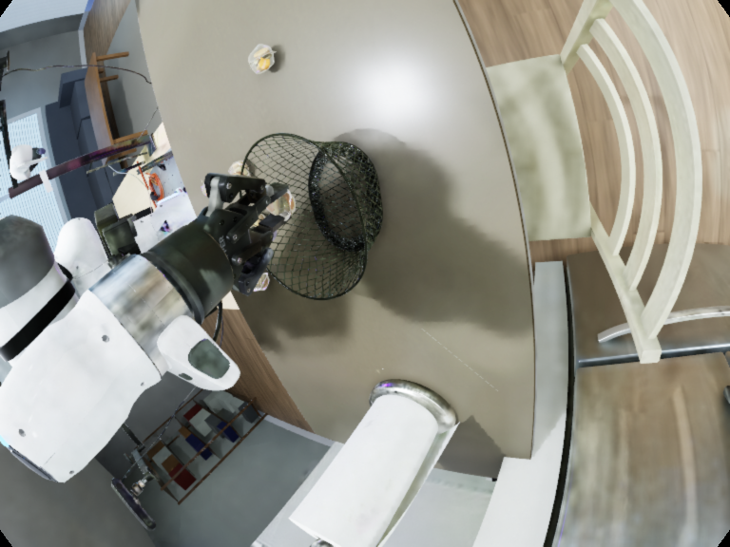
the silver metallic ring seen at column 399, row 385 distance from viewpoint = 21 inches
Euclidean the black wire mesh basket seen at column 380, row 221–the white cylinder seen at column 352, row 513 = 16 inches
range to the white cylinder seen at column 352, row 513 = 13 inches
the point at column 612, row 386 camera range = 18 inches
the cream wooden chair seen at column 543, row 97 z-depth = 17 inches
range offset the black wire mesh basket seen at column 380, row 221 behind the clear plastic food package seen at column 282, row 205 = 3 inches
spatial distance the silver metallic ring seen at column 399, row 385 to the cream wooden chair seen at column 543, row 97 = 23 inches
